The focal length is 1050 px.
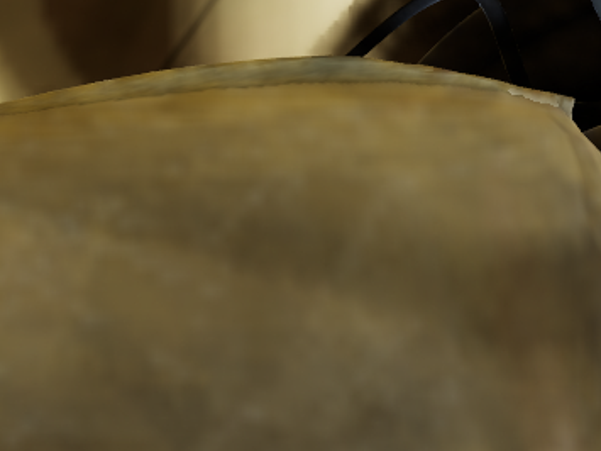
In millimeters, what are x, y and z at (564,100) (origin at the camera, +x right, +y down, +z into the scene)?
(20, -9, 83)

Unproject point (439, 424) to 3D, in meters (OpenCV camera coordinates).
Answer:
(0.007, 0.011, 0.057)

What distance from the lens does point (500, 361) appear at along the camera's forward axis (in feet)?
0.197

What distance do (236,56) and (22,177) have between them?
23.8 cm

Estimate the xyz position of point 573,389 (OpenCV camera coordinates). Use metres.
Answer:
(0.016, 0.010, 0.062)

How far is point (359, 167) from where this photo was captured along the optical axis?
61 millimetres

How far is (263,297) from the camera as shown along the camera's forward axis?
56 millimetres

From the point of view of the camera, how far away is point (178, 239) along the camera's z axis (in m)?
0.057

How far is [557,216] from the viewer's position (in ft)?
0.224

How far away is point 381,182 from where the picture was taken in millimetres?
61

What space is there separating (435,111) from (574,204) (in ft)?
0.039

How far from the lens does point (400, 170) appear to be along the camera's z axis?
0.062 m

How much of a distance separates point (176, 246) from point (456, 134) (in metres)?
0.020

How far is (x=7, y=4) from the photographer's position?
28.1 centimetres

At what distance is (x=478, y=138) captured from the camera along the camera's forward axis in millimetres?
67
